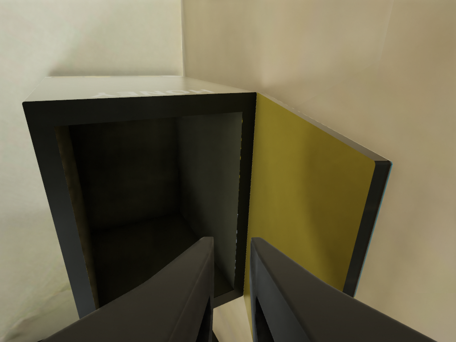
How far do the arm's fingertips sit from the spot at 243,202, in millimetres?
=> The fingertips are 90 millimetres from the spot at 243,202.
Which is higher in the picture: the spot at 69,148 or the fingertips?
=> In the picture, the spot at 69,148 appears higher than the fingertips.
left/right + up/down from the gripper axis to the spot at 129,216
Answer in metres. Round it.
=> Aligning the claw with the spot at 129,216 in the gripper frame takes 0.09 metres left and 0.08 metres down.
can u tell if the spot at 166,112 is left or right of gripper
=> Left, no doubt.
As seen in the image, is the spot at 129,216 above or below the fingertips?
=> The spot at 129,216 appears above the fingertips in the image.
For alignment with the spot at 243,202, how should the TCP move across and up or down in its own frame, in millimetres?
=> In the gripper frame, pointing the fingers straight at the spot at 243,202 calls for a shift of 8 millimetres right and 25 millimetres down.
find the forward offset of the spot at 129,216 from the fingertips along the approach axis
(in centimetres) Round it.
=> 17 centimetres.
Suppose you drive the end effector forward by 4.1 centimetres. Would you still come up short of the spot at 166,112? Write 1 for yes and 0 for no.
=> 1
